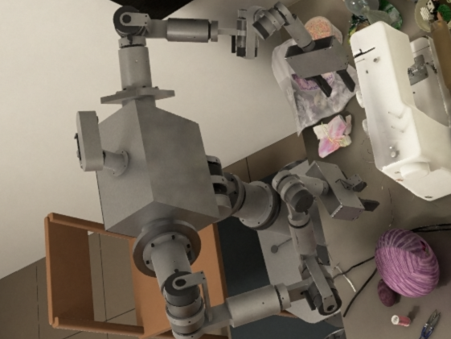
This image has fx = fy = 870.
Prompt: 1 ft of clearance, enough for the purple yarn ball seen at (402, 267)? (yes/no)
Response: Yes.

